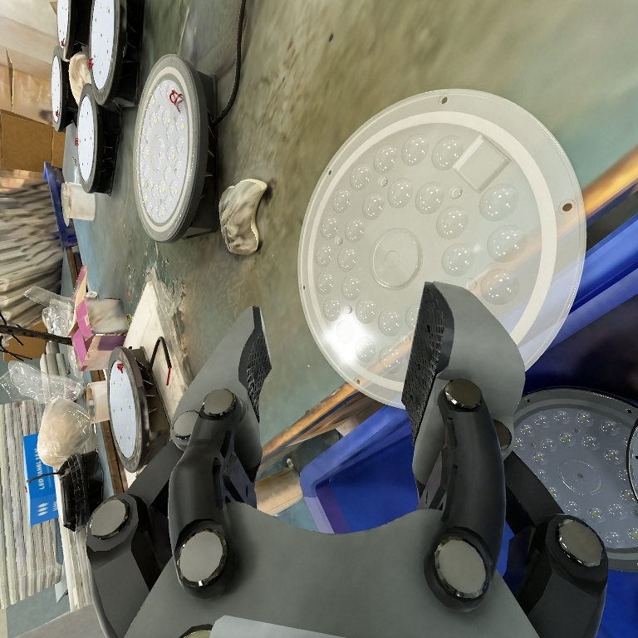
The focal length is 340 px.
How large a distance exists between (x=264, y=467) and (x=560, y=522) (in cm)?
172.1

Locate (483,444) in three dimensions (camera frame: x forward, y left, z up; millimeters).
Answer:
(65, -32, -24)

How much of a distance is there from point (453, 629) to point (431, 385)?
0.048 m

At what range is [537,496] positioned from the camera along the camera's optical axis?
0.077 m

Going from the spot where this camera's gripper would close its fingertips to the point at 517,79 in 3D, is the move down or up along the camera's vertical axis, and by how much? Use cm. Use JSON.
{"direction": "up", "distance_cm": 11.7}

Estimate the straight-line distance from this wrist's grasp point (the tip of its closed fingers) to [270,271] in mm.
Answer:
211

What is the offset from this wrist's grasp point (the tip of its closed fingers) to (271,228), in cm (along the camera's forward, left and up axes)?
(19.4, 5.4, 8.3)

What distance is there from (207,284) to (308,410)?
8.79 inches

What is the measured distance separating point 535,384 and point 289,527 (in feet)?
1.626

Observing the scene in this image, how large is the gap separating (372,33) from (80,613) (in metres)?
0.696

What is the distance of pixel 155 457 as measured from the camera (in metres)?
0.087

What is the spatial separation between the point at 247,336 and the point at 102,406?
71.4cm

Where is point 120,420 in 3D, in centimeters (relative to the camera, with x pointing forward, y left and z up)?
(56.1, 33.1, -16.9)

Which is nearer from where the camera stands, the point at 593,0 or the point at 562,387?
the point at 593,0

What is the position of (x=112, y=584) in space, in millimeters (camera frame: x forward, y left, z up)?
(64, 39, -50)

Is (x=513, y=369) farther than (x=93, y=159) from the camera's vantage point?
No

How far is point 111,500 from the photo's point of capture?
0.075 metres

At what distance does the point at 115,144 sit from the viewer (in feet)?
2.194

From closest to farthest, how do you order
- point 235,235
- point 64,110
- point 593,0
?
point 593,0
point 235,235
point 64,110

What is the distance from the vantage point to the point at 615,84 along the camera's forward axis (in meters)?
0.144

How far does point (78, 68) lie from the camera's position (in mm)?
771

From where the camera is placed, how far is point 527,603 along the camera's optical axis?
6.0cm

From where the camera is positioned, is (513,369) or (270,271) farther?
(270,271)

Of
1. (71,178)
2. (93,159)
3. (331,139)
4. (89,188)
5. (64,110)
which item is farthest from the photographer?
(71,178)

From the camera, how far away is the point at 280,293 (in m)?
0.320

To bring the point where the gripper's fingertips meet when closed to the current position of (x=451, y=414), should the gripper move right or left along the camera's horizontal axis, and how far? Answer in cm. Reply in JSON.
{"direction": "right", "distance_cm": 2.1}

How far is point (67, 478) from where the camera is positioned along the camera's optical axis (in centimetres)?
89.4
